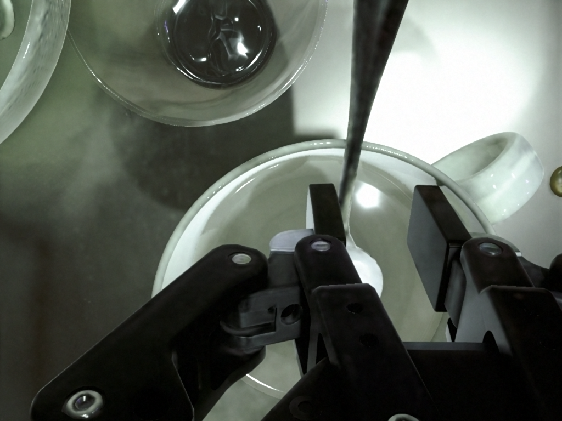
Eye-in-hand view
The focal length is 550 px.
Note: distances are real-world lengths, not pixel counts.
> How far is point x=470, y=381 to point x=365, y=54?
~7.9 cm
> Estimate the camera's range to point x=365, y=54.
~13.2 cm
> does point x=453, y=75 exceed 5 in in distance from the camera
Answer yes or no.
yes
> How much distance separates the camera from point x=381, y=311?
~9.6 cm
